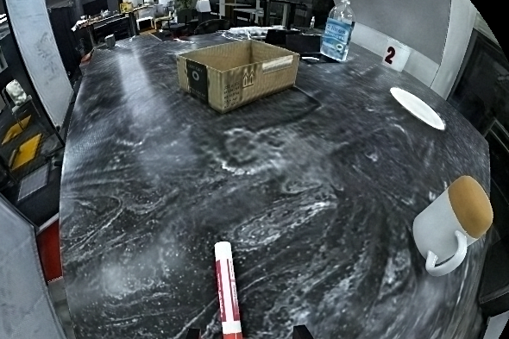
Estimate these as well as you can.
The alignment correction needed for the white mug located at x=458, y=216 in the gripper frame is 259mm right and 73mm up.
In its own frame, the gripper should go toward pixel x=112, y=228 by 162mm left and 66mm up.
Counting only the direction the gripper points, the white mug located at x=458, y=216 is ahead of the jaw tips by 16mm.
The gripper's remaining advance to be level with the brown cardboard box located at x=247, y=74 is 186mm.
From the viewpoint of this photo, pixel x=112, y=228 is 232mm away.
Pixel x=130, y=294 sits 137mm from the gripper's fingertips.
